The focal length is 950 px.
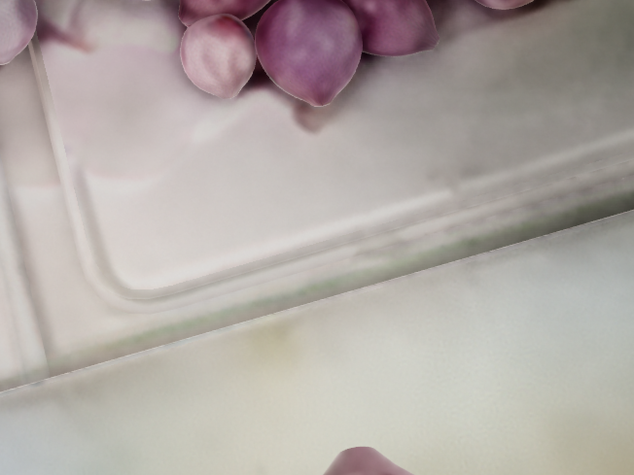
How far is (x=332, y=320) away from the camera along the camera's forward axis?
0.217 meters

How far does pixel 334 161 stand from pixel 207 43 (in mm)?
42

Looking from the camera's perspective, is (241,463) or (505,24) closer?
(241,463)

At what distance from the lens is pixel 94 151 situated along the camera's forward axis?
245 mm

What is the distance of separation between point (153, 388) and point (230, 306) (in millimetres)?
33

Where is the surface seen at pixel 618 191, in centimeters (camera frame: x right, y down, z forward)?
(7.7, -1.2, 24.0)

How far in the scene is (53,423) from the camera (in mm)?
216

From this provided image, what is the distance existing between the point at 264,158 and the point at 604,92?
88 millimetres

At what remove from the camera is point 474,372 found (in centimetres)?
21.2

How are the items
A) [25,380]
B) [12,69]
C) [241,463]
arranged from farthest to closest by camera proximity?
1. [12,69]
2. [25,380]
3. [241,463]

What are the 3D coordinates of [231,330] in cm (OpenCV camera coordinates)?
(-1.9, 2.1, 21.8)

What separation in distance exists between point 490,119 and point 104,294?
0.348ft

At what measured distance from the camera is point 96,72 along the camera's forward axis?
0.251 m

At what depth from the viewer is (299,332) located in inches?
8.54

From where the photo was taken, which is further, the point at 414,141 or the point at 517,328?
the point at 414,141

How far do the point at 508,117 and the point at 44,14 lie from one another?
0.406ft

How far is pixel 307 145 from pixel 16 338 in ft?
0.281

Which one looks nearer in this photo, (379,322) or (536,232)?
(379,322)

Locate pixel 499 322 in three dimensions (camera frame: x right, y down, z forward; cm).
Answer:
(4.1, 1.9, 21.4)

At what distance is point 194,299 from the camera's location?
0.784 ft

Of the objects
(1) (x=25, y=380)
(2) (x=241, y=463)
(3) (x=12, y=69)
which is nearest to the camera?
(2) (x=241, y=463)

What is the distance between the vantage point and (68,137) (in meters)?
0.247

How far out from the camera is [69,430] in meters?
0.215
